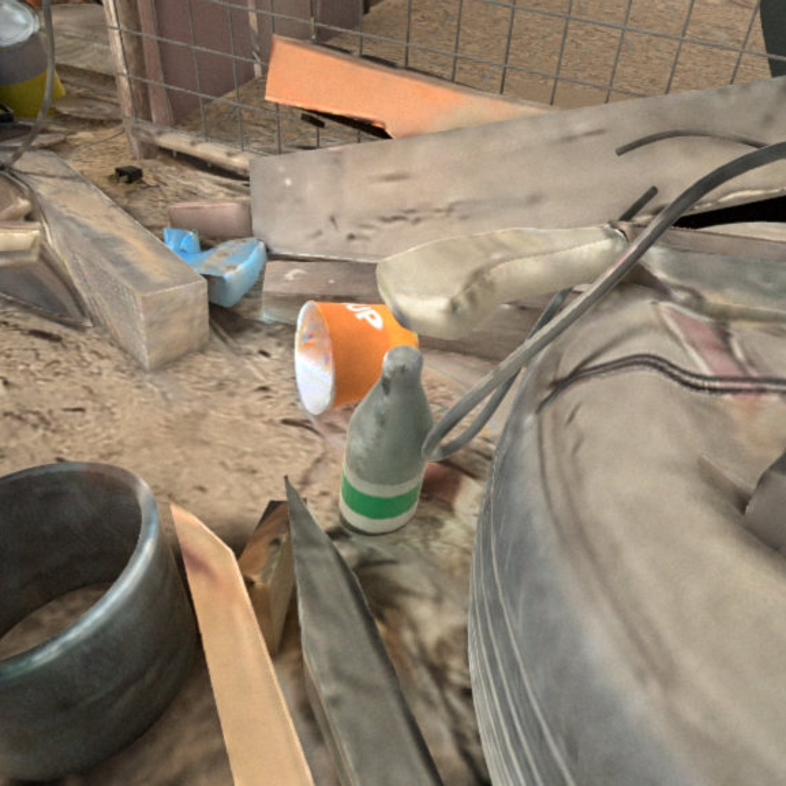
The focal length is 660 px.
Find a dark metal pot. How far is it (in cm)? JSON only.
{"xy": [4, 557], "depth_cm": 37.1}
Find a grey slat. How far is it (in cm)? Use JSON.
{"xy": [333, 648], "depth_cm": 32.6}
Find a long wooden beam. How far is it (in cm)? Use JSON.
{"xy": [146, 314], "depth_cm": 53.4}
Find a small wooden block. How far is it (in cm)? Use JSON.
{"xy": [11, 242], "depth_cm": 59.7}
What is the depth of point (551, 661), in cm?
24.7
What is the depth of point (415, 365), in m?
0.392
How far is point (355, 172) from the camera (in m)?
0.665
